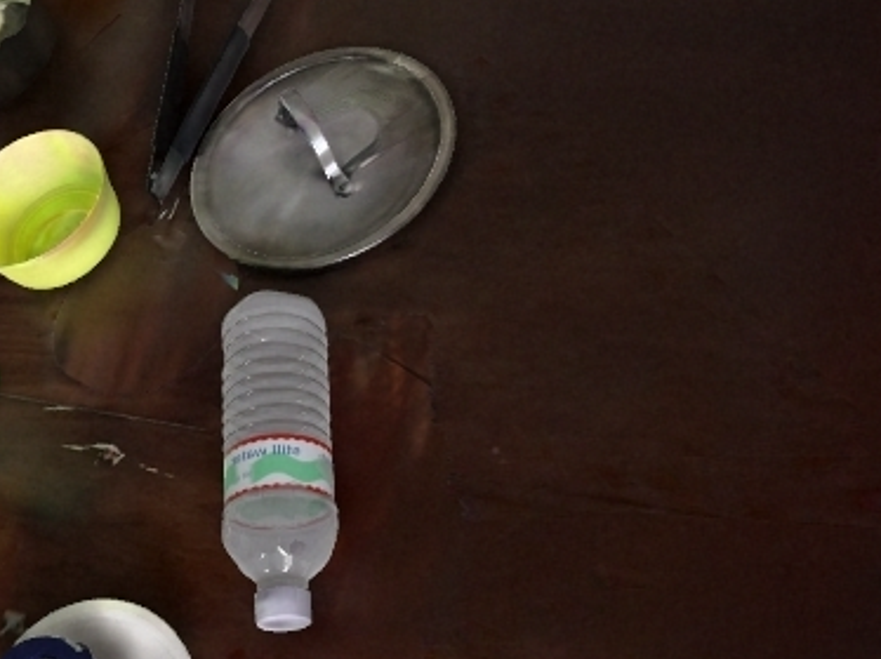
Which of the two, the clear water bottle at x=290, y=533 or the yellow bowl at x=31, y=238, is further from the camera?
yellow bowl
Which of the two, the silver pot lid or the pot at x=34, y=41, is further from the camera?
pot
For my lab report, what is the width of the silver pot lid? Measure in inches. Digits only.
7.6
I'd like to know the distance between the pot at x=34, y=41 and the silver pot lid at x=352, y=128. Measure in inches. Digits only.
12.0
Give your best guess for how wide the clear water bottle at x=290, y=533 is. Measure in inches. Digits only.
2.3
